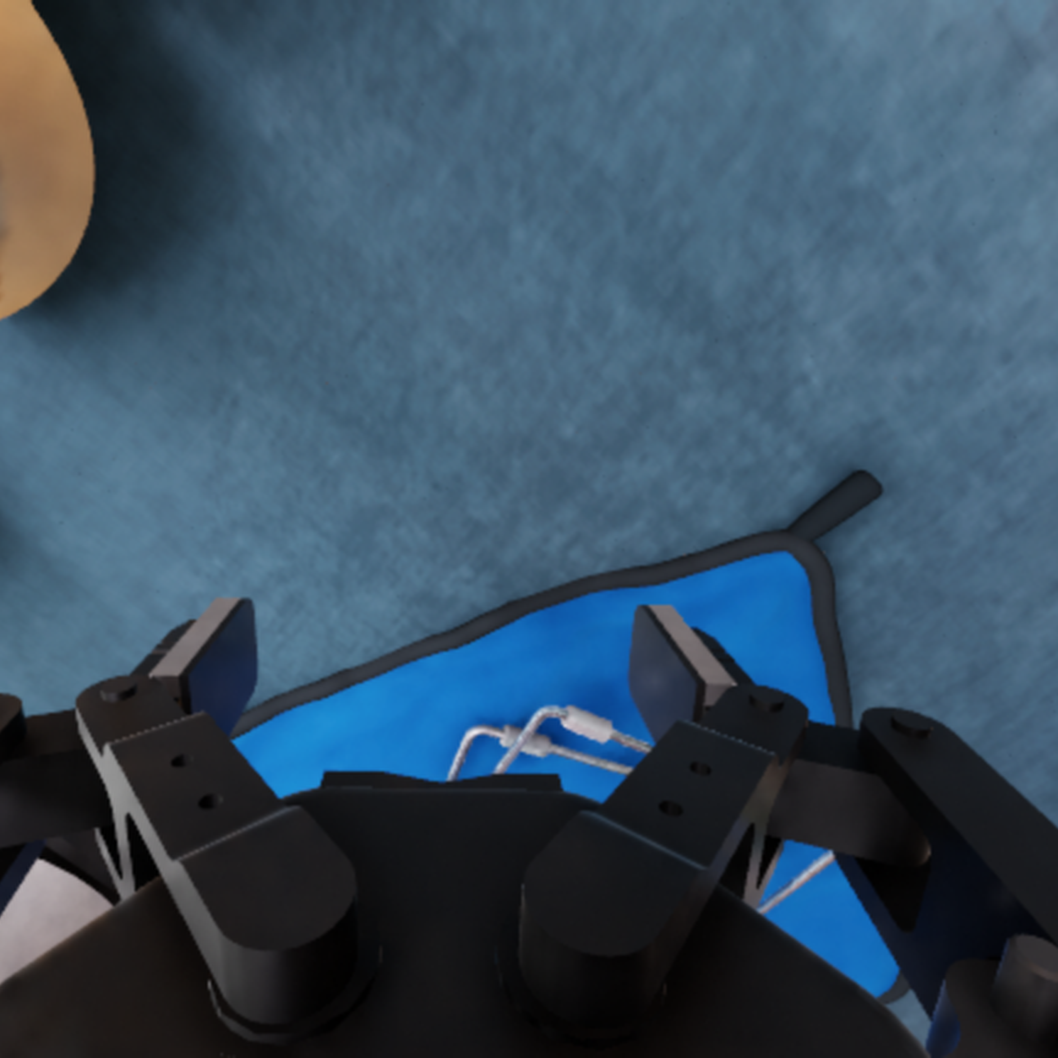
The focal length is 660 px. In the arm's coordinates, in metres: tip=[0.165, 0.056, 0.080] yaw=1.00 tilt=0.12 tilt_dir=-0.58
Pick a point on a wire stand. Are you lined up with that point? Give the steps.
Wire stand: pixel (520, 738)
Spot straight below the gripper: (446, 487)
Gap right in the picture ≈ 0.029 m
Gap up in the picture ≈ -0.094 m
Picture right, in the arm's axes = (cos(yaw), sin(yaw)) = (cos(1.00), sin(1.00)) = (0.540, 0.841)
Picture up, in the arm's axes = (-sin(yaw), cos(yaw)) = (-0.841, 0.540)
Move = gap right * picture right + gap up * picture up = 0.029 * (0.540, 0.841) + (-0.094) * (-0.841, 0.540) = (0.095, -0.026) m
Goal = tip + move = (0.165, 0.056) + (0.095, -0.026) = (0.260, 0.030) m
Length of the move = sqrt(0.095^2 + (-0.026)^2) = 0.098 m
Lined up (within 0.02 m)? 0.098 >= 0.02, so no
